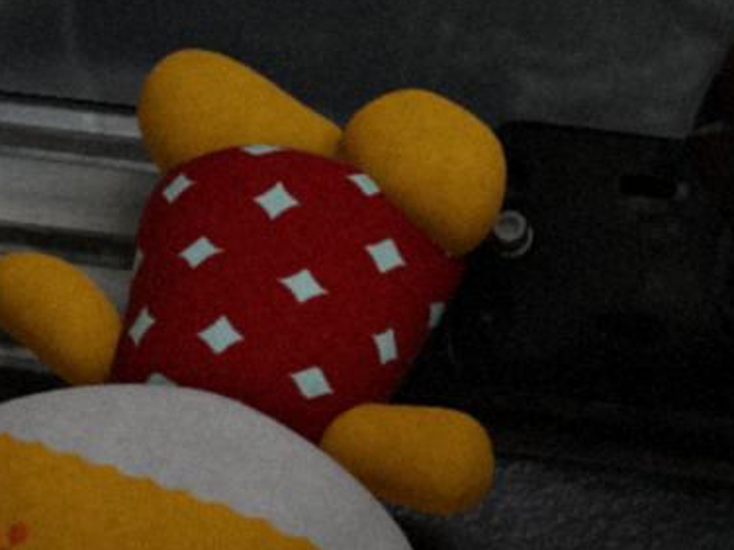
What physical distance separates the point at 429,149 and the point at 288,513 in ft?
0.353

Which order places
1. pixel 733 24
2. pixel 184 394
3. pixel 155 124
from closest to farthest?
pixel 184 394 < pixel 155 124 < pixel 733 24

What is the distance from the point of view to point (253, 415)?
75.9 centimetres

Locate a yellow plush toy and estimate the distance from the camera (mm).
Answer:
[141,500], 731 mm

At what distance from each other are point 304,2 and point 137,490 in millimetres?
200

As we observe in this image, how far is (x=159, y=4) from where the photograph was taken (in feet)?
2.918

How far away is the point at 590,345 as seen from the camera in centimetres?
79.9

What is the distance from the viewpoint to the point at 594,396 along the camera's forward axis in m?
0.803

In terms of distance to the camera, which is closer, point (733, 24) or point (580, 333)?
point (580, 333)

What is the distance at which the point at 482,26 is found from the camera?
879 mm

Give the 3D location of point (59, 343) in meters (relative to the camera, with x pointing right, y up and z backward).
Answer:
(-0.075, -0.017, -0.796)

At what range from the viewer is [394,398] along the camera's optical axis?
33.08 inches

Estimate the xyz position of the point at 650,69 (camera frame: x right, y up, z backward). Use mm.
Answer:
(76, 55, -868)

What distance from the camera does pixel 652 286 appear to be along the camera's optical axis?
0.806 metres

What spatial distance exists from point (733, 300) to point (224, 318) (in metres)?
0.125

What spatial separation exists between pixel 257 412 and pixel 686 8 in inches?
7.54

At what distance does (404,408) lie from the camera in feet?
2.555
